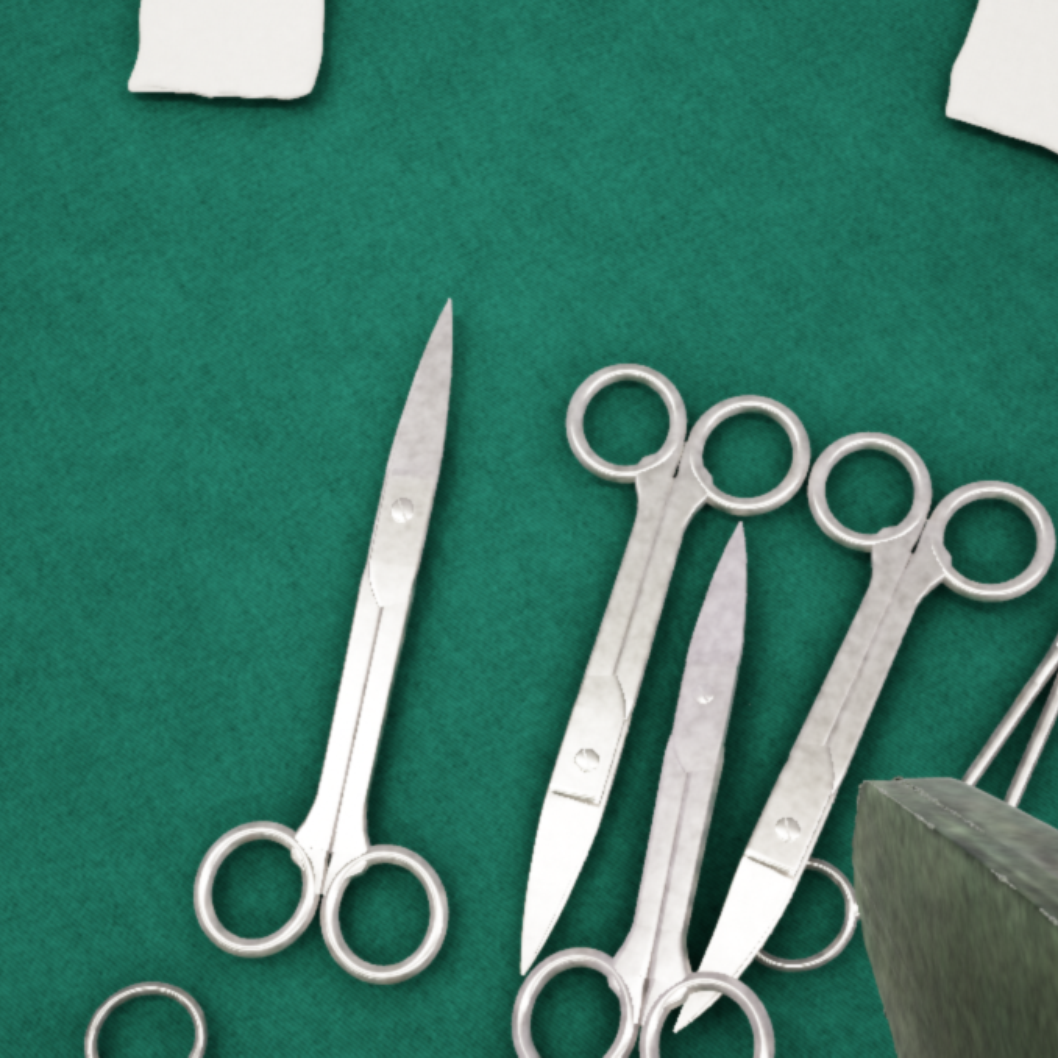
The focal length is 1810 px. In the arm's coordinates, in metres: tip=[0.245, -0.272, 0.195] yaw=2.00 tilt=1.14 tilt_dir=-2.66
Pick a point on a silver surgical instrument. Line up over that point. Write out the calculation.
Silver surgical instrument: pixel (662, 916)
Where the gripper would land: (529, 1001)
Offset right in the picture ~ 0.028 m
Offset up in the picture ~ 0.015 m
Picture right, in the arm's axes = (cos(yaw), sin(yaw)) = (cos(2.00), sin(2.00)) = (-0.416, 0.909)
Picture up, in the arm's axes = (-sin(yaw), cos(yaw)) = (-0.909, -0.416)
Move = offset right * picture right + offset up * picture up = 0.028 * (-0.416, 0.909) + 0.015 * (-0.909, -0.416) = (-0.025, 0.019) m
Goal = tip + move = (0.245, -0.272) + (-0.025, 0.019) = (0.220, -0.253) m
Length of the move = sqrt((-0.025)**2 + 0.019**2) = 0.031 m
Lined up to begin with (within 0.02 m)? 0.031 >= 0.02, so no
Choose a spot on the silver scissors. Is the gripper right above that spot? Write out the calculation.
Silver scissors: pixel (832, 718)
Where the gripper would land: (529, 1001)
Offset right in the picture ~ 0.067 m
Offset up in the picture ~ 0.054 m
Picture right, in the arm's axes = (cos(yaw), sin(yaw)) = (cos(2.00), sin(2.00)) = (-0.416, 0.909)
Picture up, in the arm's axes = (-sin(yaw), cos(yaw)) = (-0.909, -0.416)
Move = offset right * picture right + offset up * picture up = 0.067 * (-0.416, 0.909) + 0.054 * (-0.909, -0.416) = (-0.077, 0.038) m
Goal = tip + move = (0.245, -0.272) + (-0.077, 0.038) = (0.168, -0.234) m
Length of the move = sqrt((-0.077)**2 + 0.038**2) = 0.086 m
Lined up (within 0.02 m)? 0.086 >= 0.02, so no
